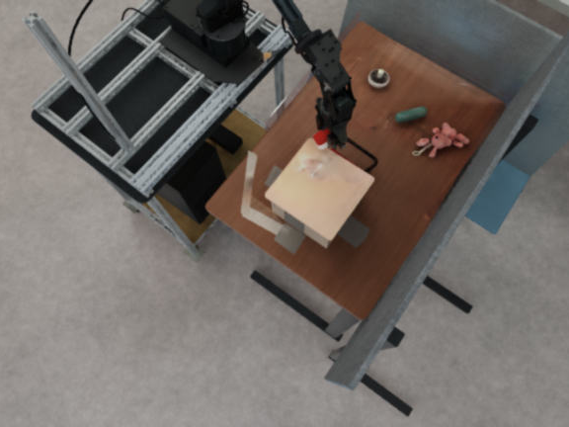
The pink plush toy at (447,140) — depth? approximately 981 millimetres
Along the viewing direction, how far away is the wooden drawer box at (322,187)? approximately 868 millimetres
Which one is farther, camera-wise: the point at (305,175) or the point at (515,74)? the point at (515,74)
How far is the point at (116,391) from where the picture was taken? approximately 1504 millimetres
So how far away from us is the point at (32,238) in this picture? approximately 1677 millimetres
